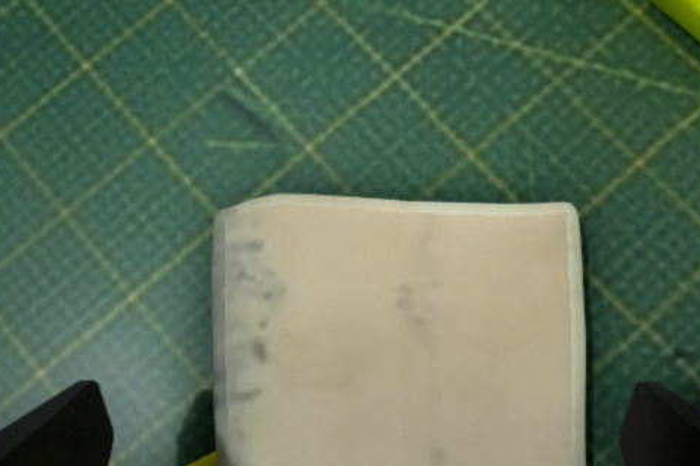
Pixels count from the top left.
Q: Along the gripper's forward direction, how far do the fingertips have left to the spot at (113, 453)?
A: 11mm.
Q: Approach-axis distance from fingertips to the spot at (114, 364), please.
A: 24mm.
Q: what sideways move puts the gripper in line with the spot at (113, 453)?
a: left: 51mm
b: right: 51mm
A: a
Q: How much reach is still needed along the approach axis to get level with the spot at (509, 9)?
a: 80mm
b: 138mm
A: a
